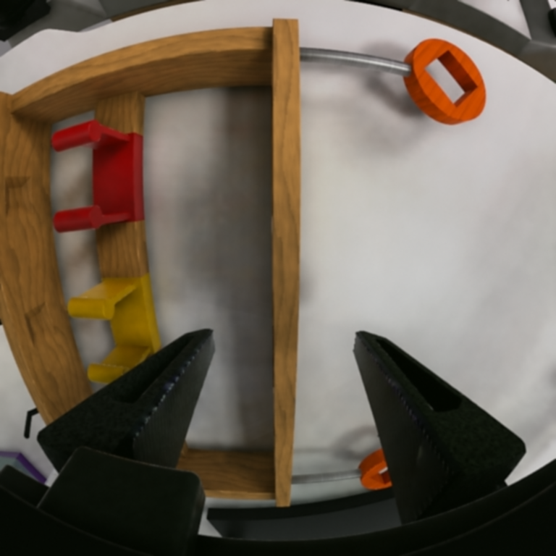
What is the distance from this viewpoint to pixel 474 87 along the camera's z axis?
7.6cm

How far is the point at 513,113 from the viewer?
97mm

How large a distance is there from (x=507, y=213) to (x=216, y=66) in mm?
160

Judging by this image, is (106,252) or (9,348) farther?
(9,348)

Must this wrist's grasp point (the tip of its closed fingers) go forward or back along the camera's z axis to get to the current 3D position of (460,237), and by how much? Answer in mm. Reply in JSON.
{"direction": "forward", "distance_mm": 20}

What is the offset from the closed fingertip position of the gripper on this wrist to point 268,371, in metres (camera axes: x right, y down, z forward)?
(-0.007, 0.024, 0.037)

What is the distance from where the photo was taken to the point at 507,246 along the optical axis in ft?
0.393

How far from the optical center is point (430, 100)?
77mm

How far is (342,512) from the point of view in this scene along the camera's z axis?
16.2cm

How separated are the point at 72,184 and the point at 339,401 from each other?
183mm

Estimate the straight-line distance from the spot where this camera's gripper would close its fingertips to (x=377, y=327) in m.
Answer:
0.057

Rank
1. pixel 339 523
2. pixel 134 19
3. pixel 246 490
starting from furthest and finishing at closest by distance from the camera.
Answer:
pixel 339 523, pixel 246 490, pixel 134 19

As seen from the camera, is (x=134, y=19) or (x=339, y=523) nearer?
(x=134, y=19)

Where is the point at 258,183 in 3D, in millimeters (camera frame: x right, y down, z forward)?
(-8, -39, 110)

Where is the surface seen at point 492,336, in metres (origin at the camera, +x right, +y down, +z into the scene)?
(0.137, 0.037, 0.136)

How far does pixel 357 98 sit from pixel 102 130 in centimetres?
10.3

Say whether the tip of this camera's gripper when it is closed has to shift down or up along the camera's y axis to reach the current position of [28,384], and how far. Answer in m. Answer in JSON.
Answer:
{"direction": "down", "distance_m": 0.028}

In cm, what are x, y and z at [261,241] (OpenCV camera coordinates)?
(-0.7, -1.6, 11.6)

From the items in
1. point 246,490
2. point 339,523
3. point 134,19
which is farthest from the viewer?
point 339,523

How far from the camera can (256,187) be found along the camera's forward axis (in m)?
0.110

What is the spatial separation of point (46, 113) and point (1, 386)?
23.0 centimetres

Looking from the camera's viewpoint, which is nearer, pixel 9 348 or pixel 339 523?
pixel 9 348

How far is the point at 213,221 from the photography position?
0.113 m

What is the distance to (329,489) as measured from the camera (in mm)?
171

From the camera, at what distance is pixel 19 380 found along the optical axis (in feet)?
0.454

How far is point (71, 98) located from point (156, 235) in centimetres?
7.5

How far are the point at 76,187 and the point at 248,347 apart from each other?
0.387 ft
